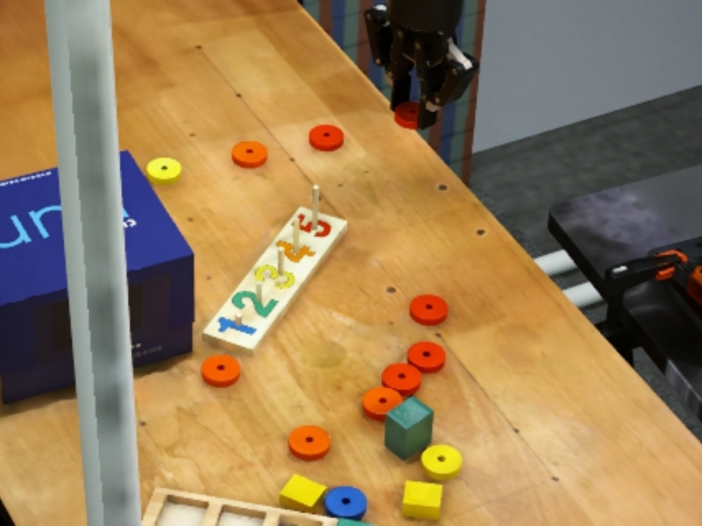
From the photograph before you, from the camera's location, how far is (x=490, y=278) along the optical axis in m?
2.16

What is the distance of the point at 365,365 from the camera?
6.730ft

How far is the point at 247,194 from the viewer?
224.3 centimetres

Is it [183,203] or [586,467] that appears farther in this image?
[183,203]

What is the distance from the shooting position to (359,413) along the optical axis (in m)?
2.00

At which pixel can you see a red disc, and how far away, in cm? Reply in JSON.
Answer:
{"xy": [426, 354], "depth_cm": 205.8}

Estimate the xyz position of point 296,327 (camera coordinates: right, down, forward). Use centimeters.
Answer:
(-5.2, 6.2, 208.8)

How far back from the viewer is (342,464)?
1.95 metres

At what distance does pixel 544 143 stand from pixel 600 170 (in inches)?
4.50

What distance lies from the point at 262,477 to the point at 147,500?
10.5 centimetres

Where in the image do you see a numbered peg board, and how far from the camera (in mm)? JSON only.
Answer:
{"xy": [308, 247], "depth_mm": 2163}

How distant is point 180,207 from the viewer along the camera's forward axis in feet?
7.29

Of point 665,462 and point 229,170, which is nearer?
point 665,462

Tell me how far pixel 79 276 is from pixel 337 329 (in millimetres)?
858

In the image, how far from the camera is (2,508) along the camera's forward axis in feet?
6.25

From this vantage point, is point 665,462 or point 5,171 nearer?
point 665,462

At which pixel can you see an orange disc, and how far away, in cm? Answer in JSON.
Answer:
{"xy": [226, 372], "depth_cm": 202.3}

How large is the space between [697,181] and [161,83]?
623mm

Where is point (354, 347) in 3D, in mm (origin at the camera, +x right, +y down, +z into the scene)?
(3, 80, 2070)

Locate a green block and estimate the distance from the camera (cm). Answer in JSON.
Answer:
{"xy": [403, 421], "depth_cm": 193.6}

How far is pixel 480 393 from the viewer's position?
6.654 feet
